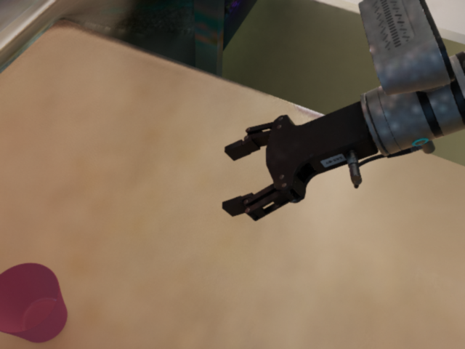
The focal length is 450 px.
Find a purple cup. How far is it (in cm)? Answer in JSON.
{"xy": [33, 303], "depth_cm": 54.4}
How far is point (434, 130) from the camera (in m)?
0.344
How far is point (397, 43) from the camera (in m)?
0.274
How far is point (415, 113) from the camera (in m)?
0.340
